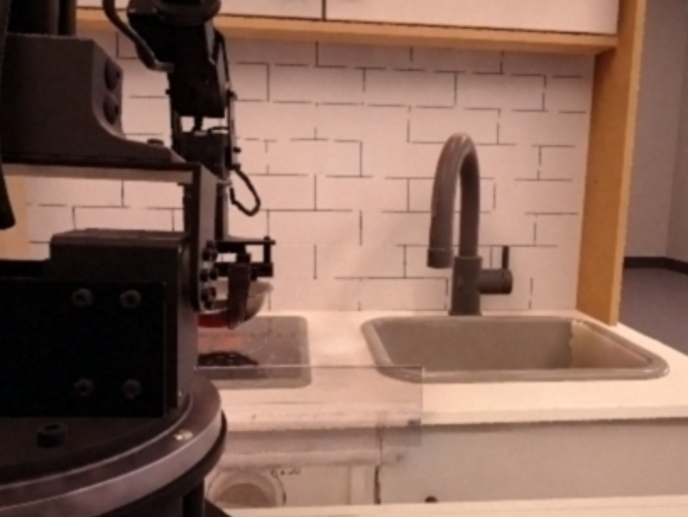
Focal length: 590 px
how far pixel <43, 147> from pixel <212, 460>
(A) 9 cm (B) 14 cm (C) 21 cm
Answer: (A)
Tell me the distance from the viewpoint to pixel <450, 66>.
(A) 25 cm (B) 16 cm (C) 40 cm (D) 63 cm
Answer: (D)
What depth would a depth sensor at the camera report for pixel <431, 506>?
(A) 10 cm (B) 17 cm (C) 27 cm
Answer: (C)
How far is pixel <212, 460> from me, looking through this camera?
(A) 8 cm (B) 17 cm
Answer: (B)
